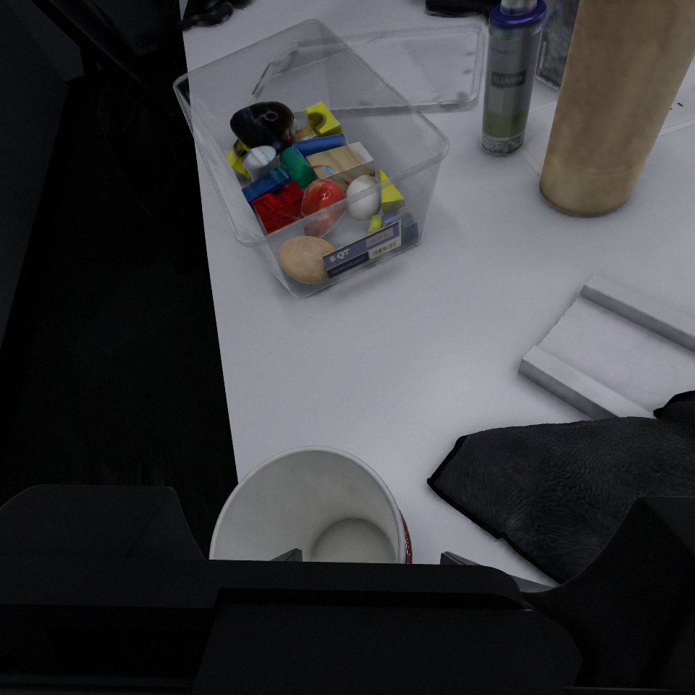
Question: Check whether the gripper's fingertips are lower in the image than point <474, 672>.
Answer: no

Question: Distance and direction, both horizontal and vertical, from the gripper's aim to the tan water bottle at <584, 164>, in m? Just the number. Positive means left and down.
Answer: [-0.200, -0.128]

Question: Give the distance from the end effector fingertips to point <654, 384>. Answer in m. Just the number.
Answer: 0.291

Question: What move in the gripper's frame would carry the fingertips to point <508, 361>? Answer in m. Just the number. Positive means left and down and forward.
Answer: [-0.126, 0.029, 0.228]

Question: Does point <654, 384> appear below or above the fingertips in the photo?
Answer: above

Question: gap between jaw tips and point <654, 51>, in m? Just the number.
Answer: 0.384

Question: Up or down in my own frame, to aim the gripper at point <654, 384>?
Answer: down

